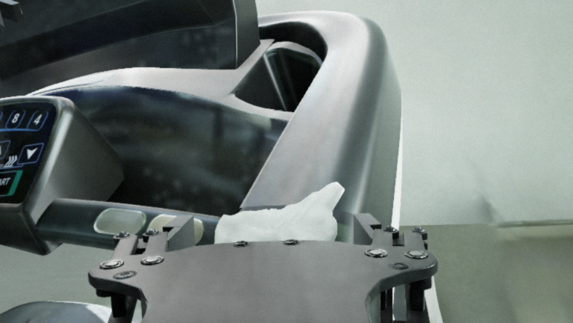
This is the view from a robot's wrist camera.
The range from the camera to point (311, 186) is 232 millimetres.
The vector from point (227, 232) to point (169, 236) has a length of 36 millimetres.
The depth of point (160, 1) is 543 millimetres.
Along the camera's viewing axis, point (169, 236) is 139 millimetres out.
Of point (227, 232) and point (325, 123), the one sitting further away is point (325, 123).
